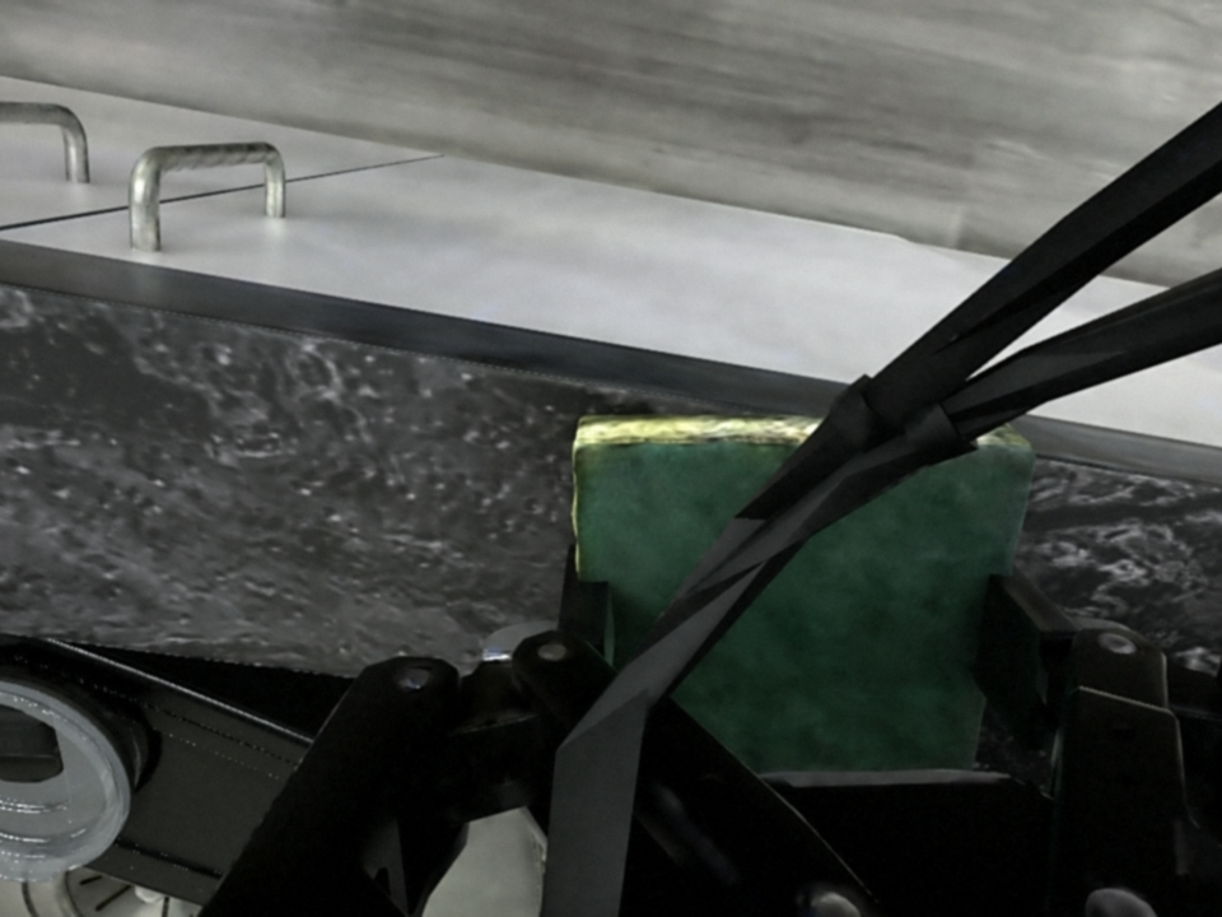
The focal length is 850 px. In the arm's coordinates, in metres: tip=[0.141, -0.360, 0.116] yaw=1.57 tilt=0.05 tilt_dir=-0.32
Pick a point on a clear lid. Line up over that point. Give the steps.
Clear lid: pixel (33, 735)
Going straight down, the gripper lands at: (755, 521)
Offset right in the picture ≈ -0.245 m
Offset up in the picture ≈ -0.126 m
Picture right, in the arm's axes = (cos(yaw), sin(yaw)) = (cos(1.57), sin(1.57)) = (0.001, 1.000)
Picture up, in the arm's axes = (-sin(yaw), cos(yaw)) = (-1.000, 0.001)
Move = offset right · picture right + offset up · picture up = -0.245 · (0.001, 1.000) + (-0.126) · (-1.000, 0.001) = (0.126, -0.245) m
Target = tip + move = (0.141, -0.360) + (0.126, -0.245) = (0.267, -0.605) m
Length of the move = √(0.126² + (-0.245)²) = 0.276 m
Lined up to begin with (within 0.02 m)? 0.276 ≥ 0.02, so no
